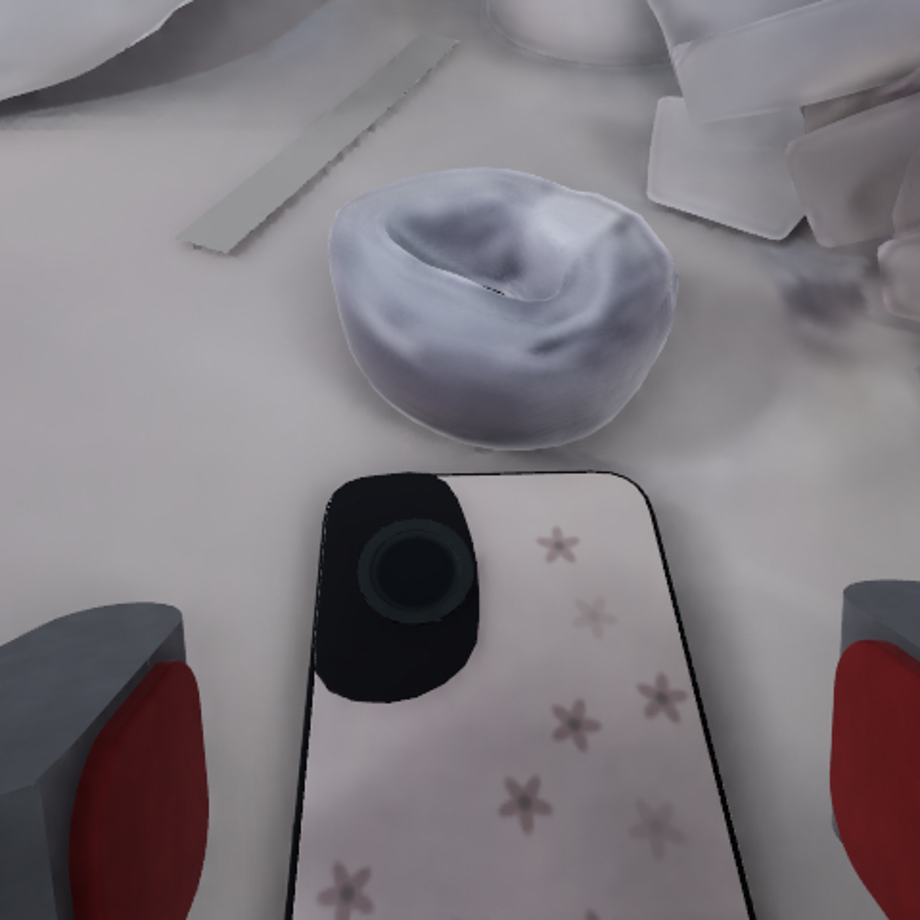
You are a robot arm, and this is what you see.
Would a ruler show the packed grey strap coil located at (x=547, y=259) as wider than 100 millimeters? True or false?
false
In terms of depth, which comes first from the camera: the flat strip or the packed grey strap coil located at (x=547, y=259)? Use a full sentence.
The nearer to the camera, of the flat strip and the packed grey strap coil located at (x=547, y=259), is the packed grey strap coil.
